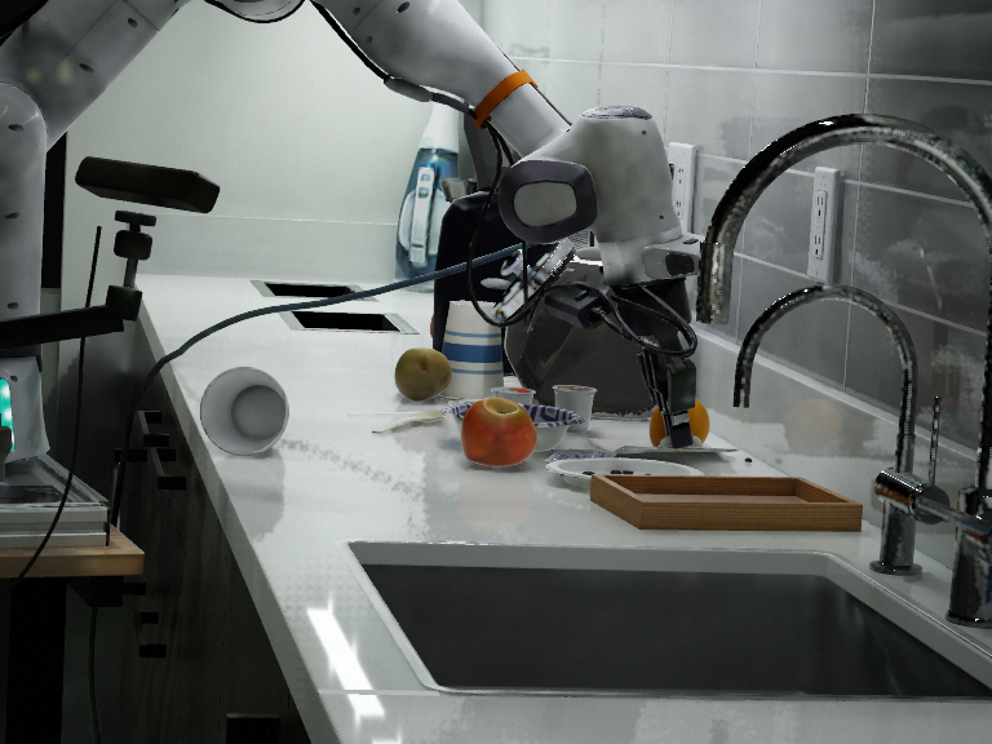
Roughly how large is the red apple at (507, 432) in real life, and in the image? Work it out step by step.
Physical span: about 7.4 cm
Opposite edges: (461, 432), (536, 432)
Apparent span = 536 - 461 = 75 px
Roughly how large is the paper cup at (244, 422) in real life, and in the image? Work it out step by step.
Physical span: about 8.8 cm
Opposite edges: (244, 366), (244, 455)
Apparent span = 455 - 366 = 89 px
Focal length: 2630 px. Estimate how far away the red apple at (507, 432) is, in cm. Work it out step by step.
Depth = focal length * physical span / apparent span = 2630 * 7.4 / 75 = 259.5 cm
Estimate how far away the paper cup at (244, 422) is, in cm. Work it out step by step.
Depth = focal length * physical span / apparent span = 2630 * 8.8 / 89 = 260.0 cm
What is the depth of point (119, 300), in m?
2.404
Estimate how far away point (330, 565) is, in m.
2.077
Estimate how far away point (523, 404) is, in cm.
284.5
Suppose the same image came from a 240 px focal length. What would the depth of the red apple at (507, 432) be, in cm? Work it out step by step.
Depth = focal length * physical span / apparent span = 240 * 7.4 / 75 = 23.7 cm
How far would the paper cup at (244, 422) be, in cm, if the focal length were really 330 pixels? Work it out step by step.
Depth = focal length * physical span / apparent span = 330 * 8.8 / 89 = 32.6 cm
